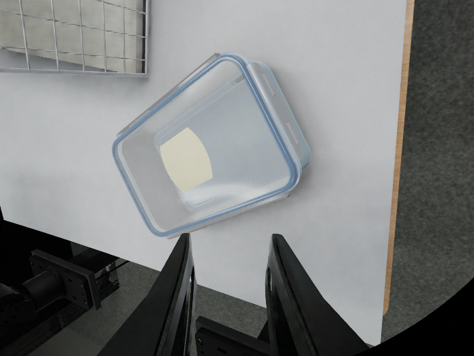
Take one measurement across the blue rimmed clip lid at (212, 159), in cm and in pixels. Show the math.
Physical size ~ 12.8 cm
Edge pixels: (175, 85), (240, 214)
Apparent size = sqrt((240 - 175)**2 + (214 - 85)**2) = 144 px
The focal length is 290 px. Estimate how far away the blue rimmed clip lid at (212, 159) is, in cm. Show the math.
Depth = focal length * physical size / apparent size = 290 * 12.8 / 144 = 25.8 cm
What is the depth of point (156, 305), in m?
0.08
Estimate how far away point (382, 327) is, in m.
0.94
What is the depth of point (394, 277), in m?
0.88
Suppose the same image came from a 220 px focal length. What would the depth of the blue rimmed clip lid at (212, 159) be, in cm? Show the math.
Depth = focal length * physical size / apparent size = 220 * 12.8 / 144 = 19.6 cm
